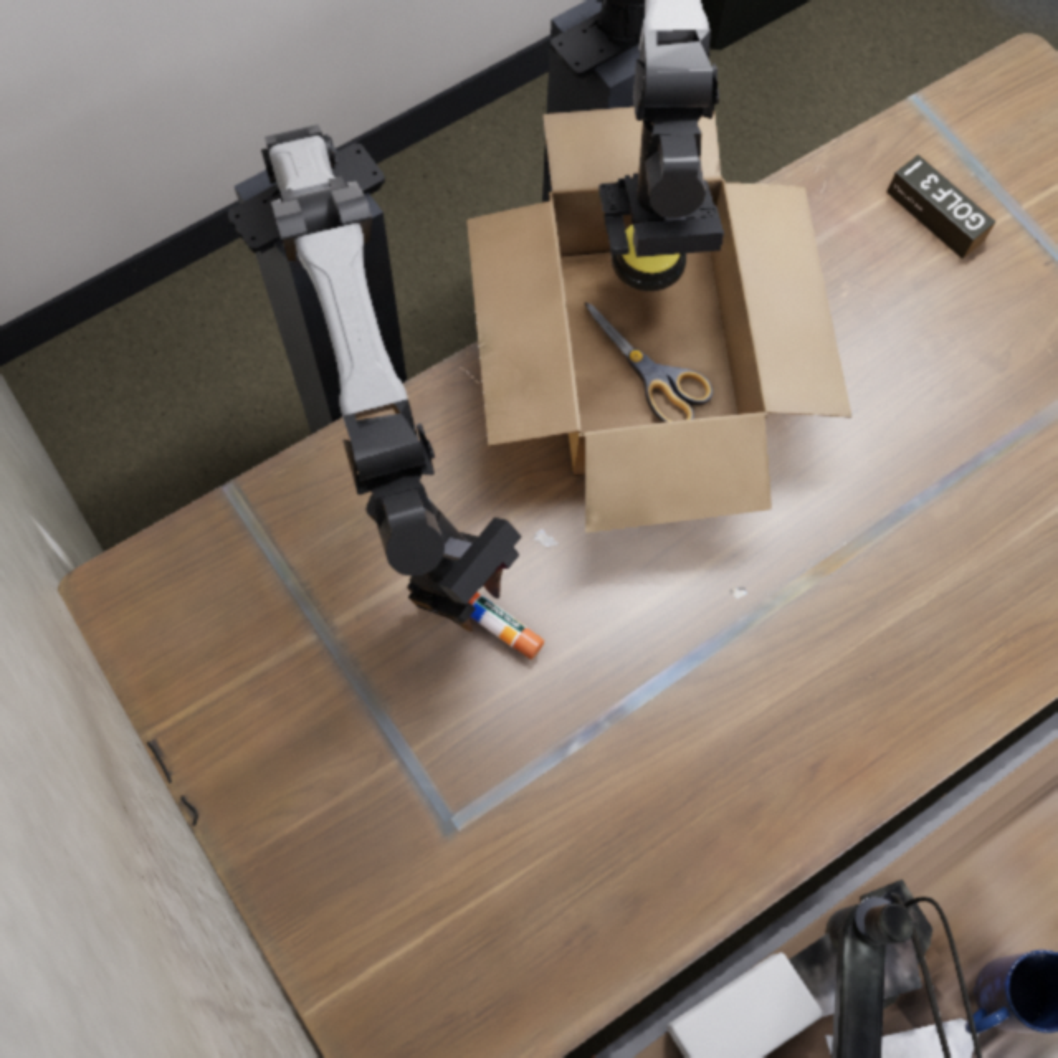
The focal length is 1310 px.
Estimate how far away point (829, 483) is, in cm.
155.9
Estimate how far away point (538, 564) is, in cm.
151.5
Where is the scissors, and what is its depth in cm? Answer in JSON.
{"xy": [652, 372], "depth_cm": 157.8}
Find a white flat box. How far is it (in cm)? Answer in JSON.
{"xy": [726, 1022], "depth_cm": 134.5}
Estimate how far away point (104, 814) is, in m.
1.001
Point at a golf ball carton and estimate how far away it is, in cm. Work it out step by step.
Pixel: (964, 235)
Edge pixels: (899, 170), (981, 242)
Size in the image = sqrt((981 - 899)^2 + (242 - 170)^2) = 109 px
True size: about 13.9 cm
Depth = focal length * true size / size in the image = 1310 * 13.9 / 109 = 167.1 cm
